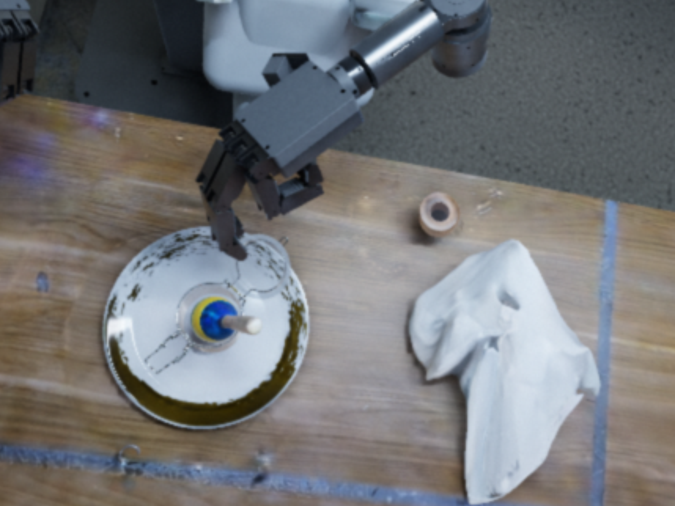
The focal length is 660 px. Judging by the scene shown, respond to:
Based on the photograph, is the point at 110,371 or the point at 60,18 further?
the point at 60,18

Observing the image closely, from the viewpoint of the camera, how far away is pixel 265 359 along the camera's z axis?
87.7cm

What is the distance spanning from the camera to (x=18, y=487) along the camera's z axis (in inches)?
32.02

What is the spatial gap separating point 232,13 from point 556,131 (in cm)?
121.3

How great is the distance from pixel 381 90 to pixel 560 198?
1.07 metres

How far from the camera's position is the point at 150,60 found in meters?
1.45

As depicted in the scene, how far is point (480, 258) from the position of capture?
0.89 m

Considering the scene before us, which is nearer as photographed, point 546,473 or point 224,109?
point 546,473

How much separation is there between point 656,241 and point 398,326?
16.32 inches

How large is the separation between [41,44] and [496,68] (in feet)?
4.37

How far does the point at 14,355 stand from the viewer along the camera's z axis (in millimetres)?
848

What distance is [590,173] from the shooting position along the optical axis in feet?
6.45

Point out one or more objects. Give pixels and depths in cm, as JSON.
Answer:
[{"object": "white cloth", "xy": [499, 318], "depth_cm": 84.5}, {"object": "tape roll", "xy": [444, 220], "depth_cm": 89.1}]

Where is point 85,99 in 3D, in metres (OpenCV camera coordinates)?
(-0.538, -0.328, 1.417)

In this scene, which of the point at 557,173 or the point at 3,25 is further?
the point at 557,173

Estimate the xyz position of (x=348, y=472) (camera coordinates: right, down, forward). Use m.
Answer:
(0.014, 0.281, 0.859)

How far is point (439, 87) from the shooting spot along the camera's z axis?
1.98m

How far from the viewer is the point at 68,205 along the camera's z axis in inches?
35.45
